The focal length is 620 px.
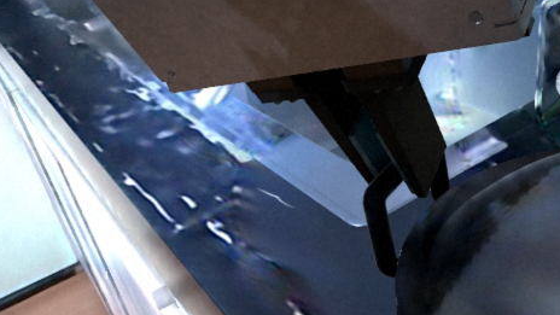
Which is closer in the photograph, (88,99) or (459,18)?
(459,18)

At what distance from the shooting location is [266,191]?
52.5 cm

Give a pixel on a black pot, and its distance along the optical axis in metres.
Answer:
(389, 175), 0.257 metres

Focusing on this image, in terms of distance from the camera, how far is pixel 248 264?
17.54 inches

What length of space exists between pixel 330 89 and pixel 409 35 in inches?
2.38

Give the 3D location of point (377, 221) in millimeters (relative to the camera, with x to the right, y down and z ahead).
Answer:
(40, 26, 253)

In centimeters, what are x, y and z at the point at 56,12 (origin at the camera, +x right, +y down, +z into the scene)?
(-43.4, -28.0, 122.6)

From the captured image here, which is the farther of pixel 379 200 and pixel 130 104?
pixel 130 104

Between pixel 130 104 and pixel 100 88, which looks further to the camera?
pixel 100 88

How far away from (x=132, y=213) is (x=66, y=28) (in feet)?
2.107

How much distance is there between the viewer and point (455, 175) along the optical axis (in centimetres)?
49.0

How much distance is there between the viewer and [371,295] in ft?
1.295

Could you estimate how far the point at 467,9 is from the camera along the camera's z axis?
17.3 centimetres

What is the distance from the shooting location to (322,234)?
45.9 cm

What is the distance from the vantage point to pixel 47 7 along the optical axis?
1275mm

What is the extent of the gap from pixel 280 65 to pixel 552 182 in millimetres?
108

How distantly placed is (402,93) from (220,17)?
0.249ft

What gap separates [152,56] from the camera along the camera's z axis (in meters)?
0.256
